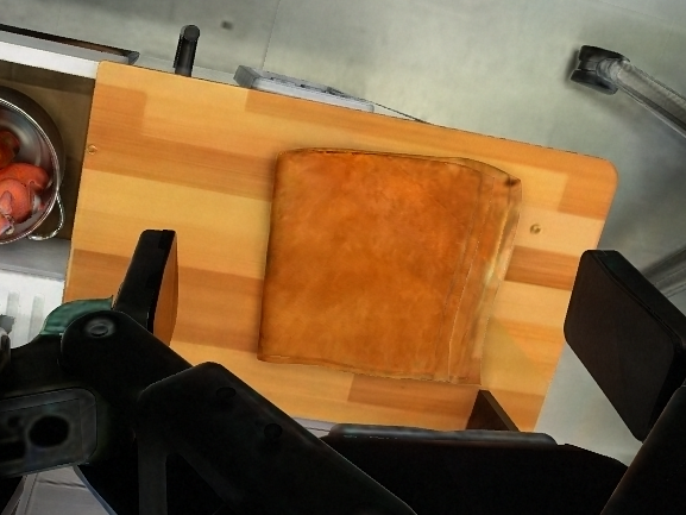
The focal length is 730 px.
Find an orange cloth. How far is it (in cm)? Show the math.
Location: (339, 265)
Endpoints: (266, 252), (502, 275)
Size in pixels = √((502 - 266)² + (275 - 252)²) = 237 px
Real size ≈ 18.7 cm
Distance from the camera = focal length · real size / size in pixels = 730 · 18.7 / 237 = 57.6 cm
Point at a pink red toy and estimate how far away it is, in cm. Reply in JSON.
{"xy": [24, 189], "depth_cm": 57.2}
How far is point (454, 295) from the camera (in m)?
0.56
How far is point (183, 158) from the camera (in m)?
0.52
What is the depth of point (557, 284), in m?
0.58
